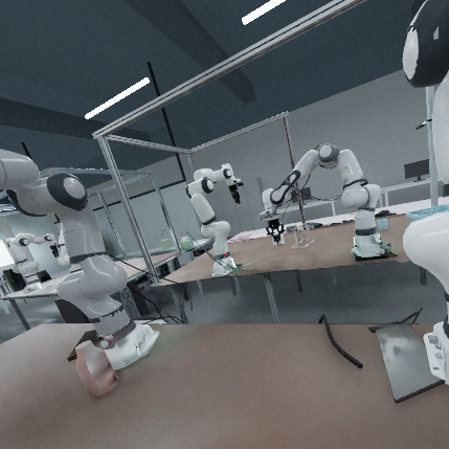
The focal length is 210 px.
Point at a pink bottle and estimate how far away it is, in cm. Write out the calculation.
Pixel: (99, 384)
Opposite edges: (81, 343), (106, 393)
Size in pixels = √((106 - 81)² + (393 - 343)²) = 56 px
Real size ≈ 18.7 cm
Distance = focal length × real size / size in pixels = 210 × 18.7 / 56 = 70.1 cm
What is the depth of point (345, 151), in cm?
126.0
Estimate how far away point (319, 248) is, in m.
1.68
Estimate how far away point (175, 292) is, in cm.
196.4
